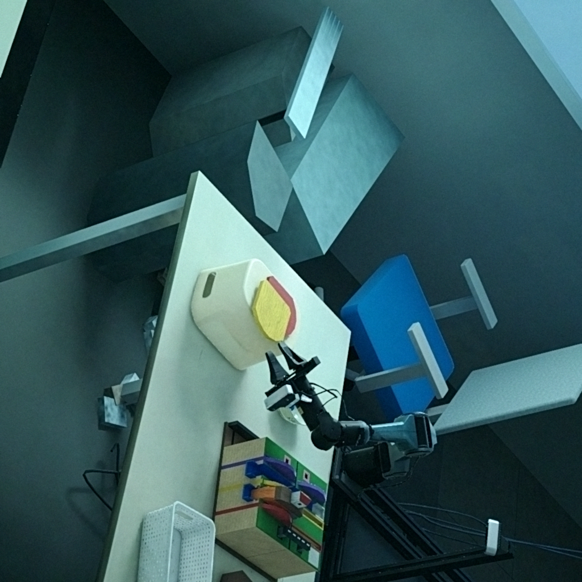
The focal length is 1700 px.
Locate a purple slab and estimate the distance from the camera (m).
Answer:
(275, 462), 3.822 m

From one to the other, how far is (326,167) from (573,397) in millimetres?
1015

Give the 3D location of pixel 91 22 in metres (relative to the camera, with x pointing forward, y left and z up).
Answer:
(5.231, 0.614, 0.828)

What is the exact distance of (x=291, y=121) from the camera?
4.836 m

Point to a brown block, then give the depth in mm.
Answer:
(285, 494), 3768 mm

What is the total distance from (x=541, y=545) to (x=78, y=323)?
1.667 meters

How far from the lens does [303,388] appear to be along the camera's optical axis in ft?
12.629

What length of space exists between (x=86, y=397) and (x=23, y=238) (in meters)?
0.477

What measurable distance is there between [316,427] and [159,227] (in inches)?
27.93

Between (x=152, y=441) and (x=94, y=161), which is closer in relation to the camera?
(x=152, y=441)

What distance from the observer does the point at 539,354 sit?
556.1 centimetres

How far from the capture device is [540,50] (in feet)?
17.002

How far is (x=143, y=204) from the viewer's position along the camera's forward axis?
4.850 m

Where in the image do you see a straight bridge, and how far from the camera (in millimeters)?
(297, 539), 3802 millimeters

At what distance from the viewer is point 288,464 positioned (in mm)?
3841

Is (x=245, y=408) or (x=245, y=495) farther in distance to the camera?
(x=245, y=408)

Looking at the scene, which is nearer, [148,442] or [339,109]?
[148,442]

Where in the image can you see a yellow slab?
(278, 311)

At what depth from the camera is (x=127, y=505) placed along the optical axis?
3572 mm

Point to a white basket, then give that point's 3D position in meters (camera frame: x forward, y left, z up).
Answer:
[156, 549], at (3.610, 0.287, -0.550)

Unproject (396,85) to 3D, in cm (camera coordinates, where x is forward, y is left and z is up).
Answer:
(542.9, -33.9, 65.8)

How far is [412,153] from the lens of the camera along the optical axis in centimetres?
567.0
